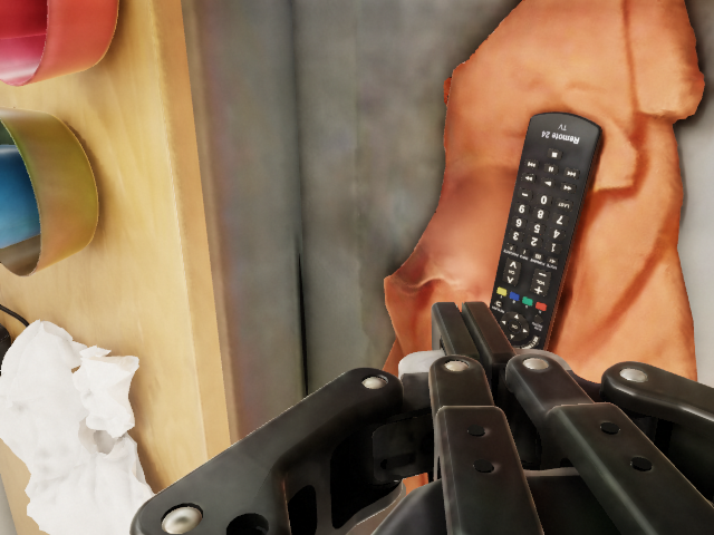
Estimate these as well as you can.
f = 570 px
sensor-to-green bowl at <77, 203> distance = 38.4 cm
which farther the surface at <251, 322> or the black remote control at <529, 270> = the surface at <251, 322>
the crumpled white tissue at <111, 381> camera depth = 41.6 cm
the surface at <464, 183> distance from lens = 46.2 cm
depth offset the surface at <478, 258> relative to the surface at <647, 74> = 12.6 cm
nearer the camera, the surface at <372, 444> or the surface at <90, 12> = the surface at <372, 444>
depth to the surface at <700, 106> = 36.2 cm
